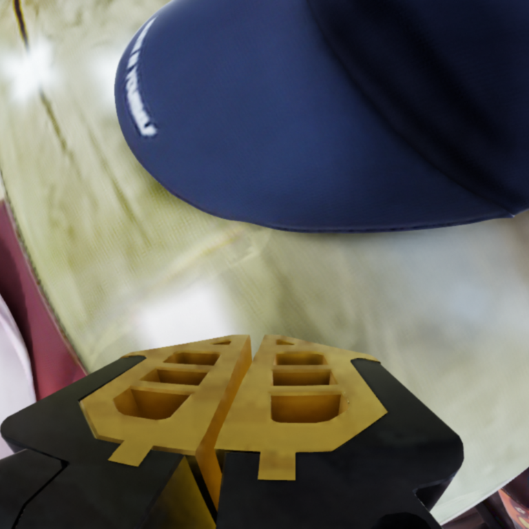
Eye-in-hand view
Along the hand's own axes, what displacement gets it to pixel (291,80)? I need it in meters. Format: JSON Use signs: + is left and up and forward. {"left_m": -0.010, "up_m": 0.078, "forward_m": 0.027}
